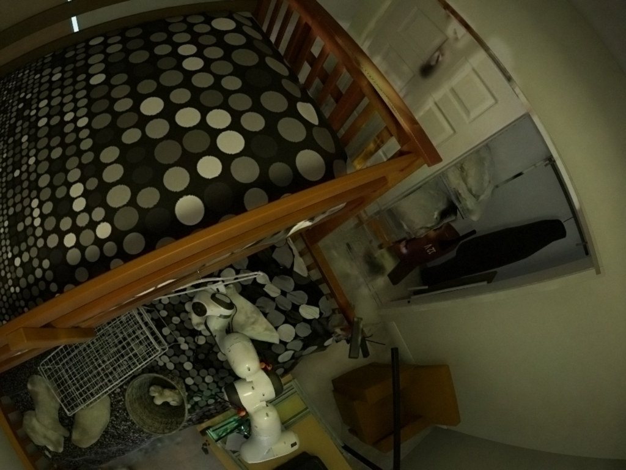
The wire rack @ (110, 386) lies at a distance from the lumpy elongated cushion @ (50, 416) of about 55.3 centimetres.
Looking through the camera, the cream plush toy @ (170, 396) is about 102.8 centimetres away.
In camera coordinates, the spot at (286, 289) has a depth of 148.8 centimetres.
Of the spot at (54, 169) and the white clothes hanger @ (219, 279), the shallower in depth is the spot at (54, 169).
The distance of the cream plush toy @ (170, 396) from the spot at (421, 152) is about 138.4 centimetres.
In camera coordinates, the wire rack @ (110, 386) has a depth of 78.0 centimetres.
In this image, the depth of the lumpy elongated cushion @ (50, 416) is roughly 71.4 centimetres.
